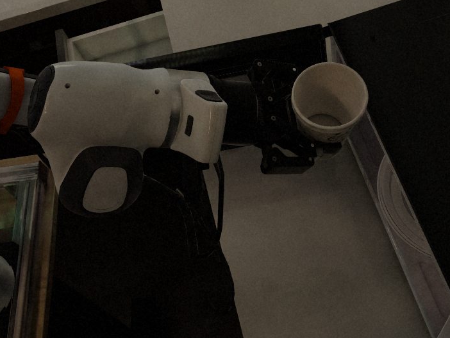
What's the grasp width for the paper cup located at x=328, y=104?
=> 0.09 meters
